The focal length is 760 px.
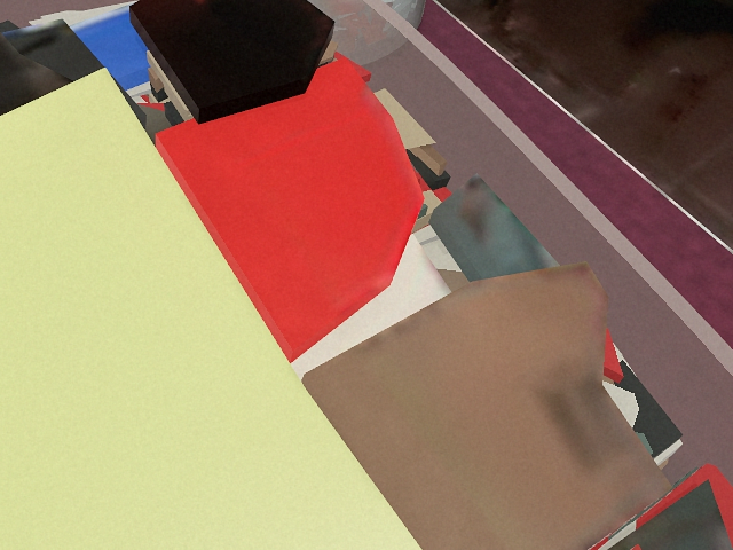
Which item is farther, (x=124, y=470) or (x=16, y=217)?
(x=16, y=217)

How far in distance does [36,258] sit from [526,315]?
0.331 feet

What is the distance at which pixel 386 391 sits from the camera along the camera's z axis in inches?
6.00

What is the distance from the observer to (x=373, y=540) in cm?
11.3

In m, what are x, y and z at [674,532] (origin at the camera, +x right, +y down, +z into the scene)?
(0.060, 0.050, 0.148)

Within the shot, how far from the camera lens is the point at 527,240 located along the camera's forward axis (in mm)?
189

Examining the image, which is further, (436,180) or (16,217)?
(436,180)

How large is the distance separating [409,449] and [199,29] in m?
0.127

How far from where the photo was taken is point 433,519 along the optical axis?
5.42 inches

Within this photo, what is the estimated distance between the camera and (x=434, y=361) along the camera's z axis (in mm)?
158

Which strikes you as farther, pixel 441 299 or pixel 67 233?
pixel 441 299

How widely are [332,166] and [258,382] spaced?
7.6 centimetres

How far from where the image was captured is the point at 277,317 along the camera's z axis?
0.159 m

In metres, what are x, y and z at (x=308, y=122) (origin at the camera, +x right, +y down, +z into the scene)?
(-0.015, -0.039, 0.196)

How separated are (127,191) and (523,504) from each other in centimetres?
9.6

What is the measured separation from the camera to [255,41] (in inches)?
7.99

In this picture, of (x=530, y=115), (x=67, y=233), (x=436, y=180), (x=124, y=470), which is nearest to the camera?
(x=124, y=470)

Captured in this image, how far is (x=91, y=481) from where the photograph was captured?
118mm

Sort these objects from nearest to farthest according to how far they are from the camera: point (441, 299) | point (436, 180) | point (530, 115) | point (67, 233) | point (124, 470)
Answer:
point (124, 470), point (67, 233), point (441, 299), point (436, 180), point (530, 115)

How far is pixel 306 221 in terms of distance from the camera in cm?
17.6

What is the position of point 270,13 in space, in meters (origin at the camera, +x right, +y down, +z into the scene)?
(-0.027, -0.073, 0.211)

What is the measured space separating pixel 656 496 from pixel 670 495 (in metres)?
0.016

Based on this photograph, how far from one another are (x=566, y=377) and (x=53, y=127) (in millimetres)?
118
